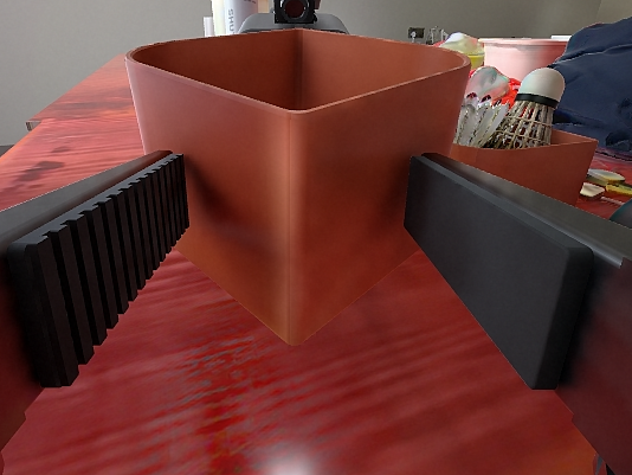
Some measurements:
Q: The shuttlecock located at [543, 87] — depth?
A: The depth is 25.7 centimeters.
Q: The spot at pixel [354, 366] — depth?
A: The depth is 16.8 centimeters.
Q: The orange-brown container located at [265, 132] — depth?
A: The depth is 7.3 centimeters.
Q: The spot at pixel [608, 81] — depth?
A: The depth is 48.5 centimeters.
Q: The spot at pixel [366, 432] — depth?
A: The depth is 14.2 centimeters.
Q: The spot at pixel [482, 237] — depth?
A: The depth is 6.5 centimeters.
